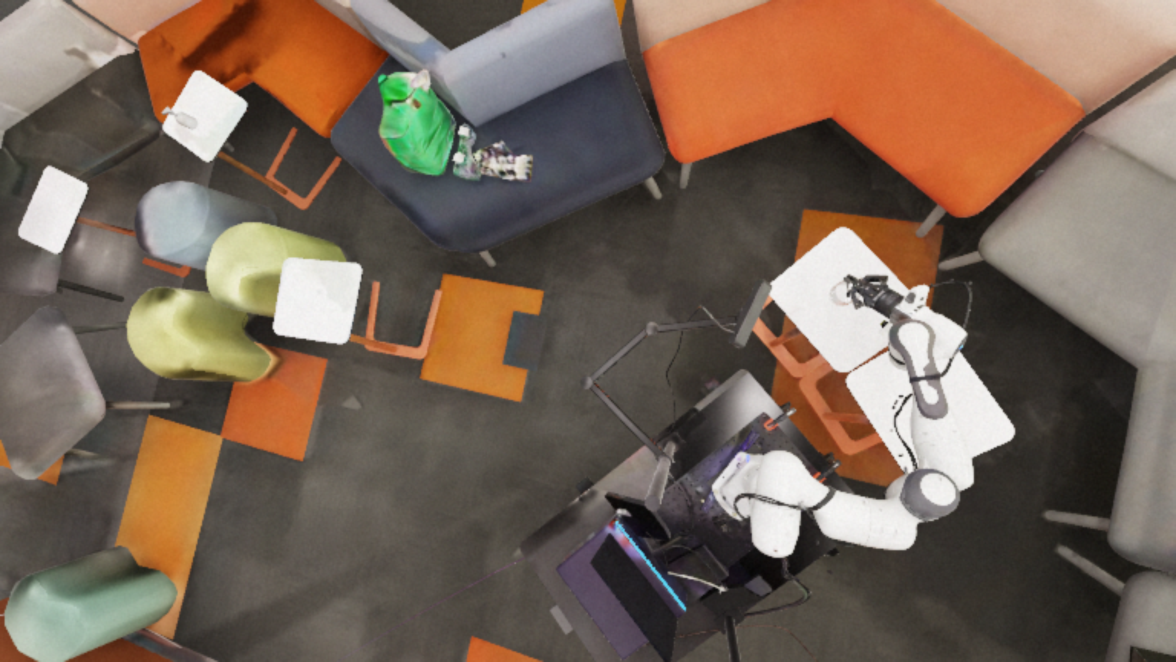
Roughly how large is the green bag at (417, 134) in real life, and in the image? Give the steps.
Actual size ≈ 41.6 cm
Opposite edges: (416, 73), (419, 172)
Size in the image = sqrt((419 - 416)^2 + (172 - 73)^2) = 99 px
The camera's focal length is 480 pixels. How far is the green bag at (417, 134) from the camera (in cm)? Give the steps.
Distance from the camera = focal length * actual size / size in the image = 480 * 41.6 / 99 = 201.7 cm
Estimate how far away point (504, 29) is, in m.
1.87
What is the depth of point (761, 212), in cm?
236.5
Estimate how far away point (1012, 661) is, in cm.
196.3
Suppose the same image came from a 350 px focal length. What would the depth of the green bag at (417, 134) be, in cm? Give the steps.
Distance from the camera = focal length * actual size / size in the image = 350 * 41.6 / 99 = 147.1 cm
